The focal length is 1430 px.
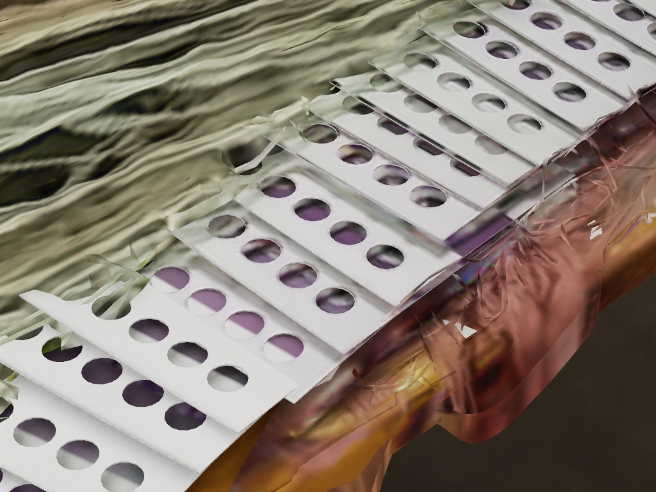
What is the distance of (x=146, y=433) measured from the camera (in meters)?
0.343

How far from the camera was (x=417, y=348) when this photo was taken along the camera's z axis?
389mm

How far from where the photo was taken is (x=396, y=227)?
396 mm

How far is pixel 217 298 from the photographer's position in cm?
38.0

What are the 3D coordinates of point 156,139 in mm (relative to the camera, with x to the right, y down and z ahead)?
(-48, -30, 402)

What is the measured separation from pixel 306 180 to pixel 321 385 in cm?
6.3

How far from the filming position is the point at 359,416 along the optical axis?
373 millimetres

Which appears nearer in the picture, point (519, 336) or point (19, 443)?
point (19, 443)

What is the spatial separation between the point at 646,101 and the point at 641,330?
30.01 inches

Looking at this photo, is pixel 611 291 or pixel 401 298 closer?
pixel 401 298

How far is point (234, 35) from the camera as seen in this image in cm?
41.8

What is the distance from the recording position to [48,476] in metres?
0.339

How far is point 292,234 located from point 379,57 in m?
0.076

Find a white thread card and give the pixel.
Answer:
[466, 150]

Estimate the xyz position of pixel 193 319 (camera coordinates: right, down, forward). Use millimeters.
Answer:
(-35, 19, 373)

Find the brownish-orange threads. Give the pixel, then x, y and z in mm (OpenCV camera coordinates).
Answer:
(556, 286), at (63, 11, 398)

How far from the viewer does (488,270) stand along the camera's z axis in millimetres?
403

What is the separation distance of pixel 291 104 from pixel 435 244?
6.3 cm

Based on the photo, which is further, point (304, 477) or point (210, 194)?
point (210, 194)
